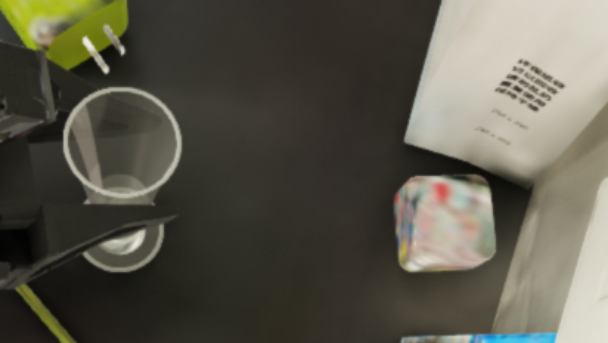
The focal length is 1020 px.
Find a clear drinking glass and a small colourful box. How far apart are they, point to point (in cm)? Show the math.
Clear drinking glass: at (101, 148), depth: about 47.1 cm
Small colourful box: at (449, 213), depth: about 54.4 cm
Difference in the image plane: about 17.3 cm
Depth difference = 54.4 - 47.1 = 7.3 cm
Total distance = sqrt(difference in the image plane^2 + depth difference^2) = sqrt(17.3^2 + 7.3^2) = 18.8 cm
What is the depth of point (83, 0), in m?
0.52
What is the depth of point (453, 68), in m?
0.48
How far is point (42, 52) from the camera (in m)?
0.34
